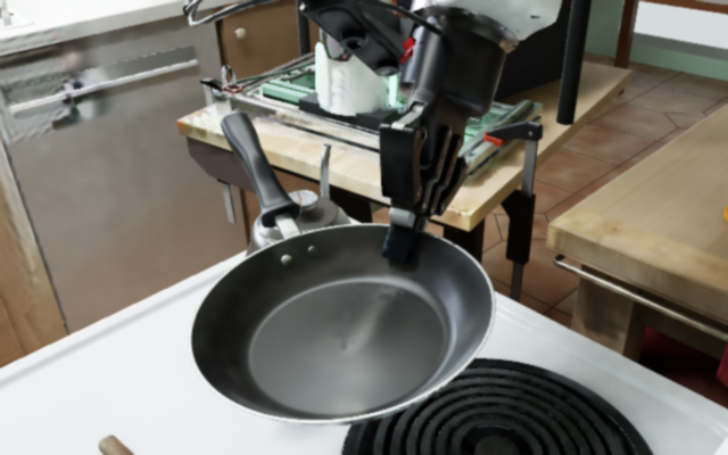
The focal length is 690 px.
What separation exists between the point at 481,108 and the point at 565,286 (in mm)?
1833

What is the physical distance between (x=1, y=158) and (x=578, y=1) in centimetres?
133.5

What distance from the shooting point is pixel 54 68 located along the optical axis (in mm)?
1629

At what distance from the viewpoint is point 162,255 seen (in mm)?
2034

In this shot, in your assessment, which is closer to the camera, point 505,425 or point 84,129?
point 505,425

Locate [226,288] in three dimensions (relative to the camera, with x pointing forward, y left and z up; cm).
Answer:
(50.1, 10.0, -4.5)

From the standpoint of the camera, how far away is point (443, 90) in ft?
1.628

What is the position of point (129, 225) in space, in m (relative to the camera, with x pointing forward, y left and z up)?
(1.921, 0.658, 0.005)

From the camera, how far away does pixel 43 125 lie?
1.659 metres

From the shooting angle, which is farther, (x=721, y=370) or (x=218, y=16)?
(x=721, y=370)

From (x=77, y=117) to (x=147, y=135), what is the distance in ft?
0.651

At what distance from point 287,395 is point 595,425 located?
282mm

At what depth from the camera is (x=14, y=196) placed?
1.683 m

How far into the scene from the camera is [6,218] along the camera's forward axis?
1689mm

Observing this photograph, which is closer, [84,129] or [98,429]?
[98,429]

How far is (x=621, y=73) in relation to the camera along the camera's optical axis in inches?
54.86

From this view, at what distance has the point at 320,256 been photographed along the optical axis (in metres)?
0.539
